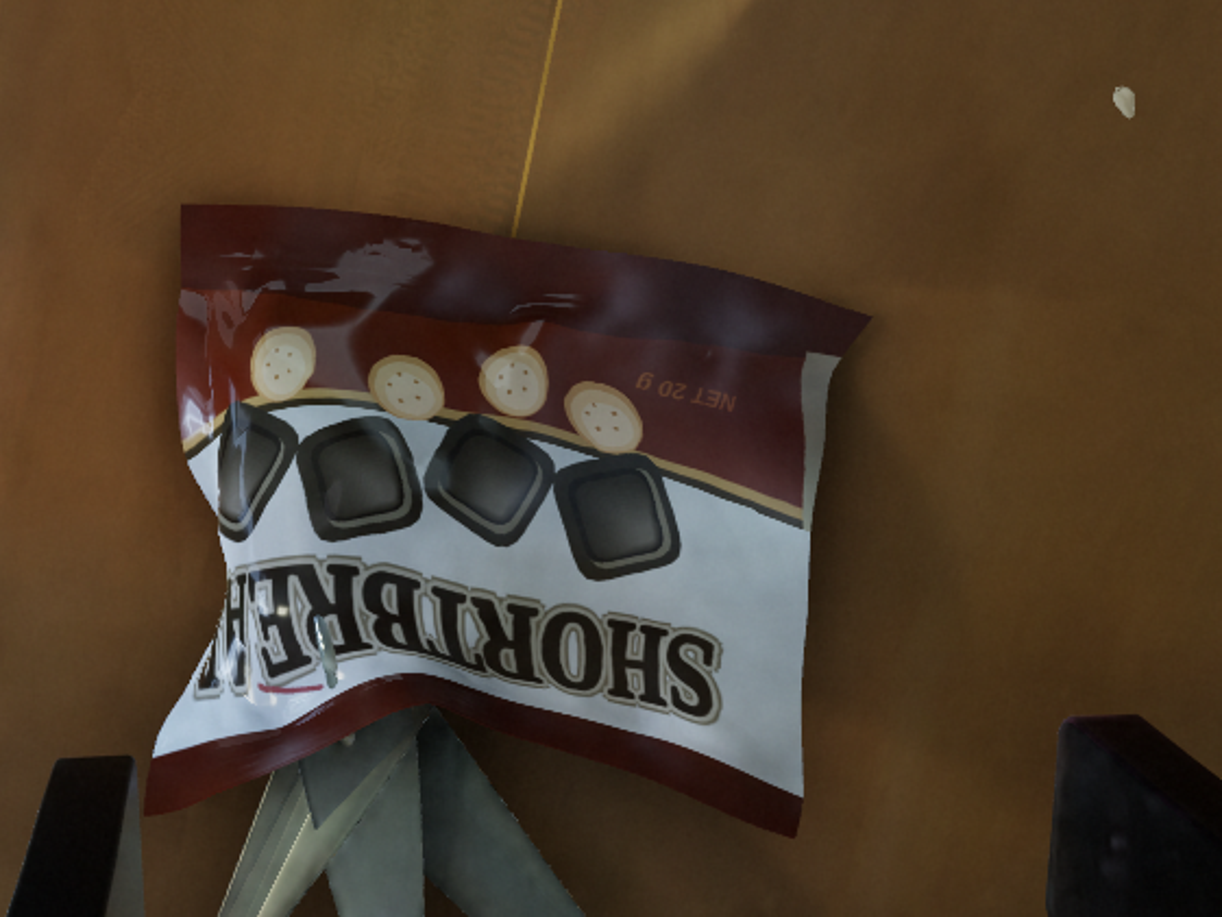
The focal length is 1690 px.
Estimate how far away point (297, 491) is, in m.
0.224
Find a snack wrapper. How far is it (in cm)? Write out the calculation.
Pixel: (423, 412)
Edge pixels: (213, 510), (809, 548)
Size in the image = sqrt((809 - 213)**2 + (548 - 510)**2) = 597 px
Physical size ~ 8.2 cm
Distance = focal length * physical size / size in the image = 1690 * 8.2 / 597 = 23.2 cm
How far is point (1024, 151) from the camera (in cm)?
25.5
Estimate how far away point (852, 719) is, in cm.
26.1
